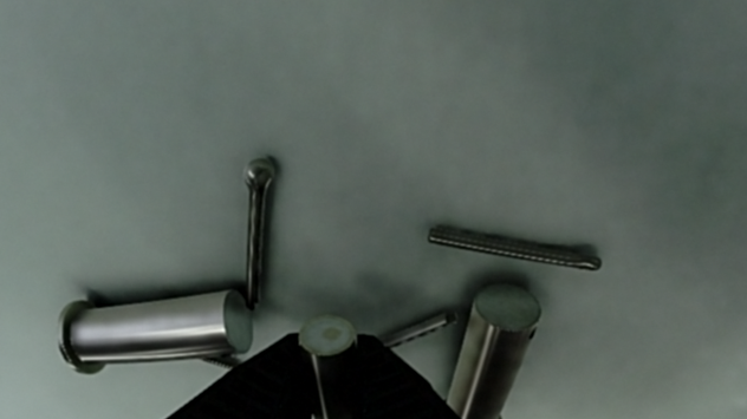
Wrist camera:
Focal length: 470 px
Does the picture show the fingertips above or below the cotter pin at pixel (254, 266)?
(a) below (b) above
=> a
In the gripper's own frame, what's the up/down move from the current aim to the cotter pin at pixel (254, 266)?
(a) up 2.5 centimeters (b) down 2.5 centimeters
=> a
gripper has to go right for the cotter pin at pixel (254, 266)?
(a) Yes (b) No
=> b
